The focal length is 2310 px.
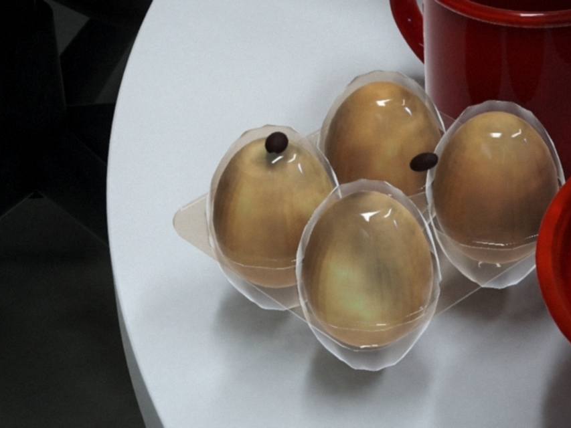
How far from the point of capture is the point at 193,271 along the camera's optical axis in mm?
802

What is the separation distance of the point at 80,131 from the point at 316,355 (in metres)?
1.145

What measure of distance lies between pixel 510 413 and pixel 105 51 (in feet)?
4.265

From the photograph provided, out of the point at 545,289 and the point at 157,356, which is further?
the point at 157,356

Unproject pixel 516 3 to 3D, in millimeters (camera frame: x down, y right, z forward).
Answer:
(-79, 87, 870)

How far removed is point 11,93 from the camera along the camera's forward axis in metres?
1.849

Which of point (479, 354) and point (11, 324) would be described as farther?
point (11, 324)

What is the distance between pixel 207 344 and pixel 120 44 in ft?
4.218

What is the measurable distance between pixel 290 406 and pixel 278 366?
20 mm

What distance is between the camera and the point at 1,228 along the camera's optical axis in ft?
6.582

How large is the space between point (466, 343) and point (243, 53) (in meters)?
0.195

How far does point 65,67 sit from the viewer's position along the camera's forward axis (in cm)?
195.7

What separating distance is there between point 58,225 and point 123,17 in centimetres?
60.7

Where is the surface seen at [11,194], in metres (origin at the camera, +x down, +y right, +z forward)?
(-0.015, -0.222, 1.871)

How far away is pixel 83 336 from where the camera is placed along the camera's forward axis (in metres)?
1.885

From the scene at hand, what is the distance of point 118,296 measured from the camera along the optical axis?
2.606 feet

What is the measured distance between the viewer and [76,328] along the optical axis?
74.54 inches

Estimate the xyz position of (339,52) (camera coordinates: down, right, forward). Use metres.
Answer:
(-0.063, 0.021, 0.906)

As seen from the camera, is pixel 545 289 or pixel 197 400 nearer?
pixel 545 289

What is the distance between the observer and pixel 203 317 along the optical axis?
30.80 inches

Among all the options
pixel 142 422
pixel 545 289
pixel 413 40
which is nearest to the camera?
pixel 545 289

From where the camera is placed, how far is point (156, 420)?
74.9 cm

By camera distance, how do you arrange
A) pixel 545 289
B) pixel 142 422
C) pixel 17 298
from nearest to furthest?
1. pixel 545 289
2. pixel 142 422
3. pixel 17 298
